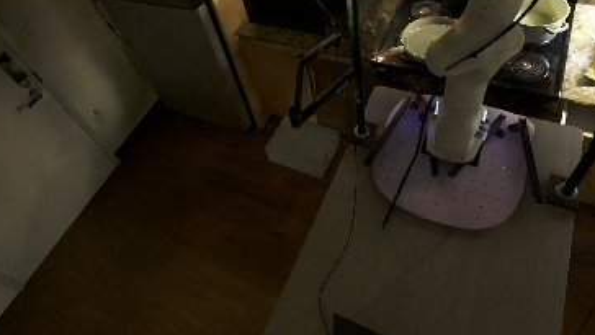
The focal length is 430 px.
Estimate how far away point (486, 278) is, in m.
1.153
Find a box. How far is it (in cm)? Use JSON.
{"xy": [313, 151], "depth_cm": 265.1}
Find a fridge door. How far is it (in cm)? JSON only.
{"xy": [174, 58], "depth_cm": 259.6}
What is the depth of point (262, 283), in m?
2.352
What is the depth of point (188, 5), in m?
2.144
